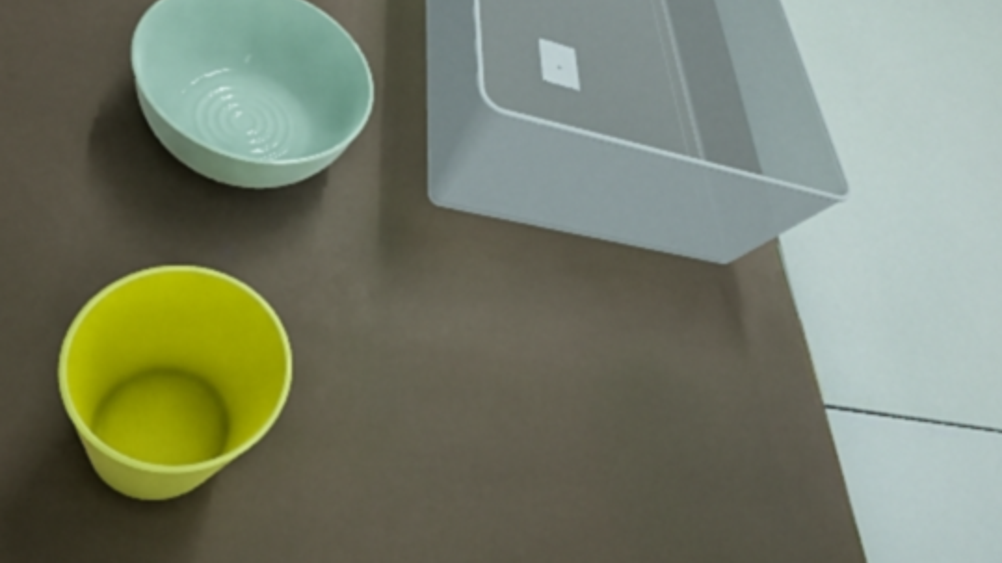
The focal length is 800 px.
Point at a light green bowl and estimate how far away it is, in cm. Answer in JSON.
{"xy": [212, 60], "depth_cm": 45.0}
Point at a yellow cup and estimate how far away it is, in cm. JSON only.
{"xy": [207, 352], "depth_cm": 34.4}
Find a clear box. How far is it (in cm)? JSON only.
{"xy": [625, 99], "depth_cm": 59.4}
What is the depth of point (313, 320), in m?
0.402
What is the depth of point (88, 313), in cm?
28.2
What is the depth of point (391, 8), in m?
0.548
